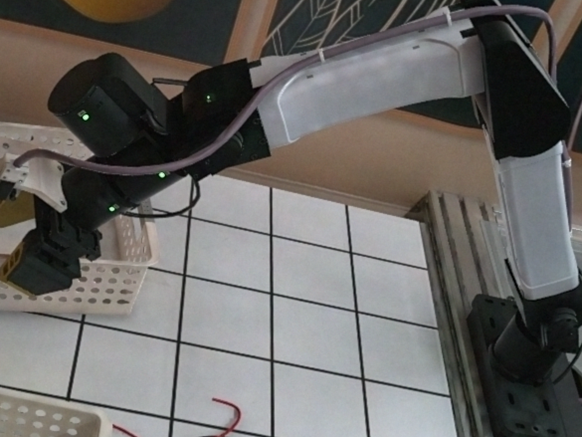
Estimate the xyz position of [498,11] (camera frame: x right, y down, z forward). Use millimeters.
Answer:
(163, -163, 801)

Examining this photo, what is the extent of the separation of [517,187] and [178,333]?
14.50 inches

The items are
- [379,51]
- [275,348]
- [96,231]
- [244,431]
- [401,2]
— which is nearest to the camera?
[379,51]

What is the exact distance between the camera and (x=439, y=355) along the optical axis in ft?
3.640

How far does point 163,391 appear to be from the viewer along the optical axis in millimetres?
950

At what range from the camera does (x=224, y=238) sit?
114.8 cm

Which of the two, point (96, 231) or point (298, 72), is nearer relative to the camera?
point (298, 72)

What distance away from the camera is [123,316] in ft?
3.307

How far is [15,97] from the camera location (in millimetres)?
1229

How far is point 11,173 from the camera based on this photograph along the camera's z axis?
78.4 cm

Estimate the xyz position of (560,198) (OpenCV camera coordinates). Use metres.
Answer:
(0.242, -0.017, 0.912)

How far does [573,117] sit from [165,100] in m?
0.651

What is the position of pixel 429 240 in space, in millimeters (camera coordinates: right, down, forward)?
(179, 29, 1301)

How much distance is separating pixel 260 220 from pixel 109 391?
338 mm

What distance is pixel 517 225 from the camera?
3.045 feet

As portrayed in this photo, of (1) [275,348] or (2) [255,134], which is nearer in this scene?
(2) [255,134]

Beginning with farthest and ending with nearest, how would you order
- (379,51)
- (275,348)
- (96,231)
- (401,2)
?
(401,2)
(275,348)
(96,231)
(379,51)

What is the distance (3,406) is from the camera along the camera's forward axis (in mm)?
879

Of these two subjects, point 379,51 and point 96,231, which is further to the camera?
point 96,231

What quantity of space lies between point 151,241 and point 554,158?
0.388 metres

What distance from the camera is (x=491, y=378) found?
1074mm

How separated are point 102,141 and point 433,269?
58.4 cm

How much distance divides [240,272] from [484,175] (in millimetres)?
406
